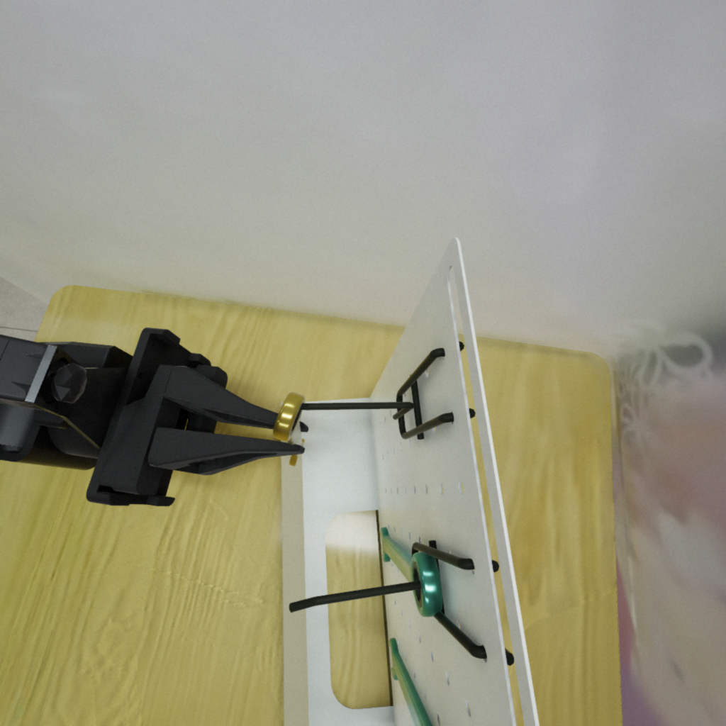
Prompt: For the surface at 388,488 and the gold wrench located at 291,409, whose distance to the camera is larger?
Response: the surface at 388,488

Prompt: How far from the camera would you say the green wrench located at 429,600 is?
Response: around 6.6 in

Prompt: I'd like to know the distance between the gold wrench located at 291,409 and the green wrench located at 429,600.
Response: around 3.9 in

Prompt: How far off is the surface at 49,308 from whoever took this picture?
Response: around 16.8 in

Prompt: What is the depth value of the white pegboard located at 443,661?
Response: around 7.1 in

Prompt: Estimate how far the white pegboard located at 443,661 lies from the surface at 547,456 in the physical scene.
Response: around 9.9 in

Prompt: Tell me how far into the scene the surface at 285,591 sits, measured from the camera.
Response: around 13.5 in

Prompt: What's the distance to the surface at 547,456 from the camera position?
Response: around 15.2 in

